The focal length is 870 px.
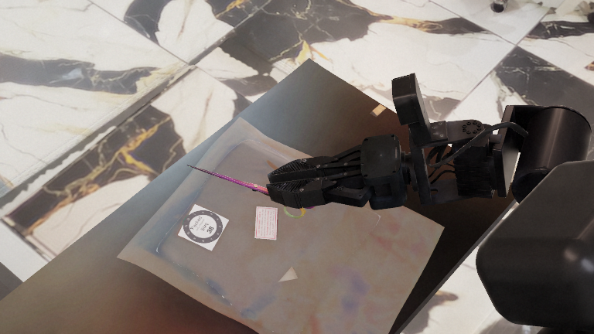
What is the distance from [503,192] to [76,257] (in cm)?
55.8

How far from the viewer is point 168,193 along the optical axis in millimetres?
1218

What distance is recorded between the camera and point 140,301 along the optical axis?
111.2 cm

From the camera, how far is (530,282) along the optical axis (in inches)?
24.13

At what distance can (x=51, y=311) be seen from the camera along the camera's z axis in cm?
109.7

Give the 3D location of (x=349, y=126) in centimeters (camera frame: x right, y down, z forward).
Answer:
(8.0, -6.1, 130.7)

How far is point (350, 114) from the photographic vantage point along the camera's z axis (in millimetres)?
1322

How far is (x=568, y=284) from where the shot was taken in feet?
1.929

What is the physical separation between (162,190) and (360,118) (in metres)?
0.320

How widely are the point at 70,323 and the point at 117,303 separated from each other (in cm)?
6.2

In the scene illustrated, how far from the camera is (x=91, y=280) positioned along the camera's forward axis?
1.128 m

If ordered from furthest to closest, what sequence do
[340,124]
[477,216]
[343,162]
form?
[340,124], [477,216], [343,162]

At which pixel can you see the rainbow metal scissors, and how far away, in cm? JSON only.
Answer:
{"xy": [250, 185], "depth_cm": 110.9}

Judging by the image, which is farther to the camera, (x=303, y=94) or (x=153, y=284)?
(x=303, y=94)

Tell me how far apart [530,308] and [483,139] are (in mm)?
418

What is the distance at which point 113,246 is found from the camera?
116.1 cm

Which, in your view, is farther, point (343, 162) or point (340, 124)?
point (340, 124)

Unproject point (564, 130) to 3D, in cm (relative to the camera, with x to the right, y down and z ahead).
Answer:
(31.3, -4.3, 101.3)
